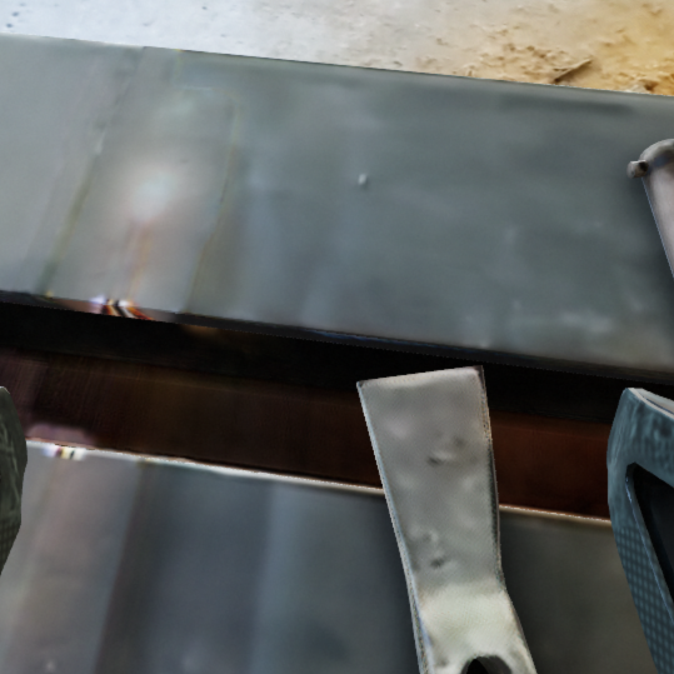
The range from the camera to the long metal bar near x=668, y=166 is 240 millimetres.
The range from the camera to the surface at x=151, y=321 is 403 millimetres.
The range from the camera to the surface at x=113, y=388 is 466 millimetres.
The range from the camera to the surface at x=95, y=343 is 451 millimetres.
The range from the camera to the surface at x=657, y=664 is 81 millimetres.
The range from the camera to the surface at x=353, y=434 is 448 millimetres.
